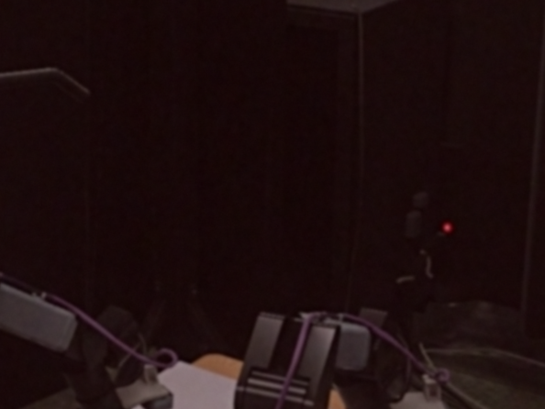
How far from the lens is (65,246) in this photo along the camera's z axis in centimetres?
305.2

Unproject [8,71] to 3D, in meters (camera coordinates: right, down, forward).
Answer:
(-0.578, -0.293, 2.809)

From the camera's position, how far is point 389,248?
3.63 metres

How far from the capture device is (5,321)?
5.365 feet

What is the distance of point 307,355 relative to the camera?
1409 millimetres

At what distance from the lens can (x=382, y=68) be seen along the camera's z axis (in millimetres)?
3379

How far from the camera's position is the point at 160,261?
3.25m

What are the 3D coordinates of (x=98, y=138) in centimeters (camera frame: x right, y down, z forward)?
(-41.7, -16.0, 308.5)

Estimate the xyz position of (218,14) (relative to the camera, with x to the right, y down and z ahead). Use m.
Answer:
(-0.129, -0.458, 3.095)

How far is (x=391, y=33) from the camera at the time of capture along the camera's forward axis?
11.114 ft

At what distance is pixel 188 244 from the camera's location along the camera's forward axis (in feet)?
10.62

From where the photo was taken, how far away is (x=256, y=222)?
10.678 feet

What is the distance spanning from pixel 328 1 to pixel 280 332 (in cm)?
202.0
